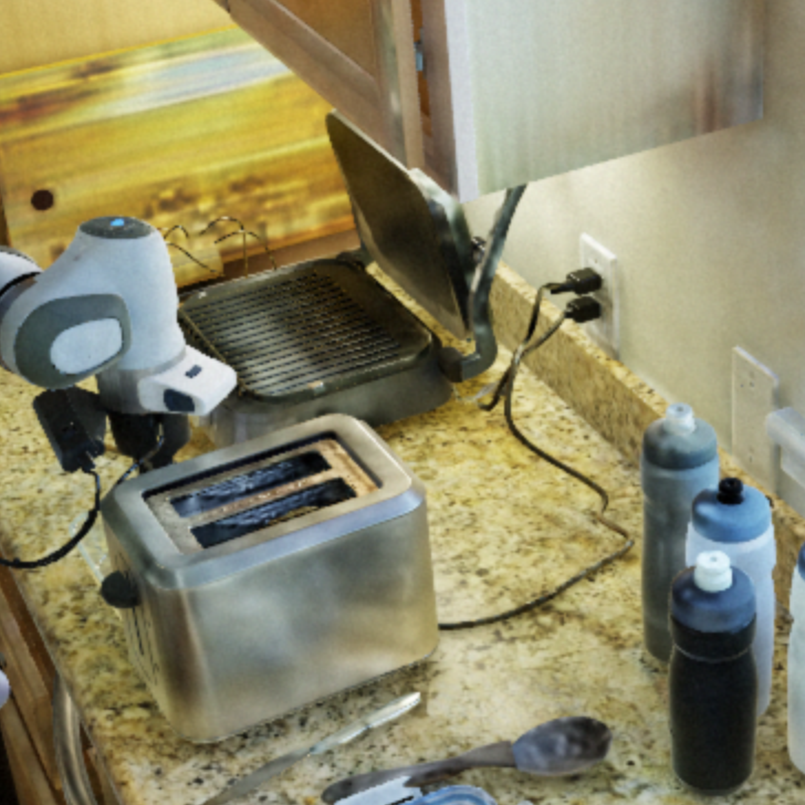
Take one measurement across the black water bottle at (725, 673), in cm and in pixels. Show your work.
True span: about 7.2 cm
Opposite edges: (668, 673), (758, 673)
Span in the image = 758 - 668 = 90 px
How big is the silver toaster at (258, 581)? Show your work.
True span: about 29.1 cm
Opposite edges: (124, 627), (428, 525)
Span in the image = sqrt((428 - 124)^2 + (627 - 525)^2) = 321 px
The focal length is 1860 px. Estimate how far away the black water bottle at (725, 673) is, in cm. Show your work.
Distance from the camera = focal length * true span / span in the image = 1860 * 7.2 / 90 = 148.8 cm
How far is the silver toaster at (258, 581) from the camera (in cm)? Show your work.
Distance from the camera = focal length * true span / span in the image = 1860 * 29.1 / 321 = 168.6 cm
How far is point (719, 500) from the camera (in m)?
1.55
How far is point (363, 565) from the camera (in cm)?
163.2
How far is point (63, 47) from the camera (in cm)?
227.6
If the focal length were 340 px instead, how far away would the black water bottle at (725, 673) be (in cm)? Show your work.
Distance from the camera = focal length * true span / span in the image = 340 * 7.2 / 90 = 27.2 cm
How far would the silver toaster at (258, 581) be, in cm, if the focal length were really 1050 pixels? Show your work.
Distance from the camera = focal length * true span / span in the image = 1050 * 29.1 / 321 = 95.2 cm
